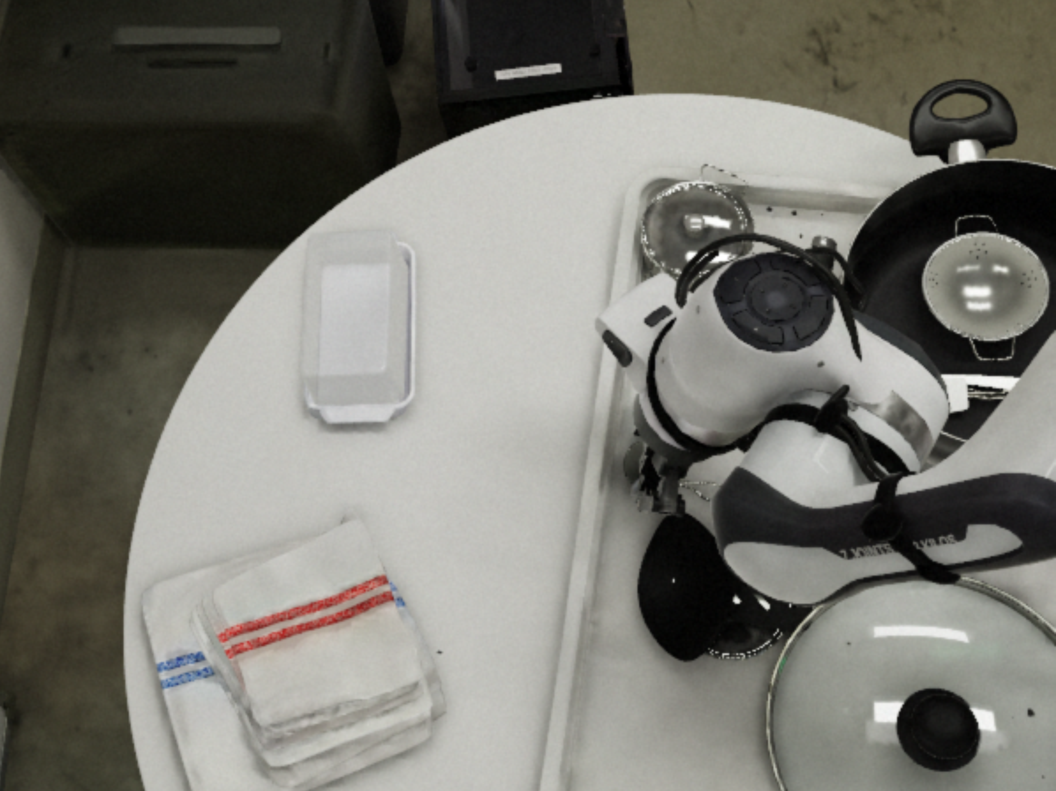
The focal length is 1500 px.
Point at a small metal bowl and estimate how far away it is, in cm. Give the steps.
Pixel: (989, 293)
Opposite edges: (936, 248), (1032, 326)
Size in the image = sqrt((1032 - 936)**2 + (326 - 248)**2) = 124 px
Physical size ~ 9.7 cm
Depth = focal length * physical size / size in the image = 1500 * 9.7 / 124 = 117.3 cm
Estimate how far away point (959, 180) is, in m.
1.22
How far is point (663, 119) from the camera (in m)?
1.38
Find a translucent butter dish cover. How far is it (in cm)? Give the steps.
Pixel: (373, 302)
Opposite edges: (350, 405), (356, 231)
Size in the image = sqrt((356 - 350)**2 + (405 - 231)**2) = 174 px
Physical size ~ 15.1 cm
Depth = focal length * physical size / size in the image = 1500 * 15.1 / 174 = 130.2 cm
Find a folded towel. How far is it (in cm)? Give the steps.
Pixel: (325, 664)
Opposite edges: (268, 559), (363, 750)
Size in the image = sqrt((363 - 268)**2 + (750 - 559)**2) = 213 px
Physical size ~ 17.0 cm
Depth = focal length * physical size / size in the image = 1500 * 17.0 / 213 = 119.7 cm
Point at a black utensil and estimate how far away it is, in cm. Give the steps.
Pixel: (678, 620)
Opposite edges: (657, 642), (711, 535)
Size in the image = sqrt((711 - 657)**2 + (642 - 535)**2) = 120 px
Physical size ~ 9.7 cm
Depth = focal length * physical size / size in the image = 1500 * 9.7 / 120 = 121.2 cm
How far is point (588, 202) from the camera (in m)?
1.36
